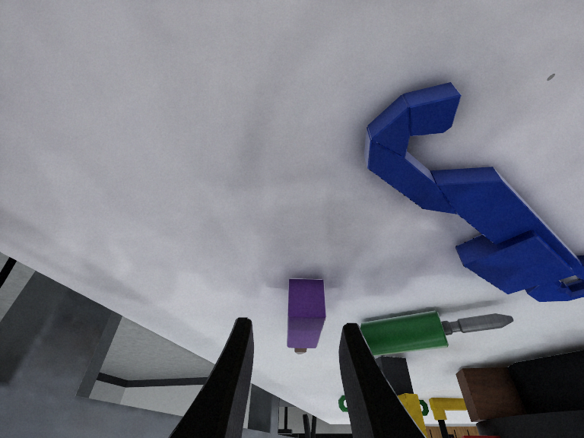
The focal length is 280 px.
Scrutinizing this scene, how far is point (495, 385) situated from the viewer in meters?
0.227

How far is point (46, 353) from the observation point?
15.4cm

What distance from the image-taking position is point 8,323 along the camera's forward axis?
16.4 cm

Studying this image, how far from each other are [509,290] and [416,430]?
69 mm

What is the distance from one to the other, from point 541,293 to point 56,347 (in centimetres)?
24.9

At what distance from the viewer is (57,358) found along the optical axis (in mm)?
159

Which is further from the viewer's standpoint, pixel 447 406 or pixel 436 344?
pixel 447 406

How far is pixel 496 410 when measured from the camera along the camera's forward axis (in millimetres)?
217

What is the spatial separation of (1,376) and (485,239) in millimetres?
230

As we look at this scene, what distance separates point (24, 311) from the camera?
0.167 metres

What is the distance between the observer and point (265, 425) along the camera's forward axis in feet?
1.441

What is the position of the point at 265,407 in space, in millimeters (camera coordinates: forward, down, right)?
(455, 307, -44)

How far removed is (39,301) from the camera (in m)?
0.169

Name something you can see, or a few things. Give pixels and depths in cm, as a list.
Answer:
- purple block (299, 304): 11.7 cm

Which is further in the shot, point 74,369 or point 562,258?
point 74,369

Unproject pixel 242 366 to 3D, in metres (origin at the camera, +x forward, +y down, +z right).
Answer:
(0.099, 0.053, -0.017)

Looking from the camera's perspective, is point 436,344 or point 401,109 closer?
point 401,109

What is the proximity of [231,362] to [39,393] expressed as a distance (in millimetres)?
131
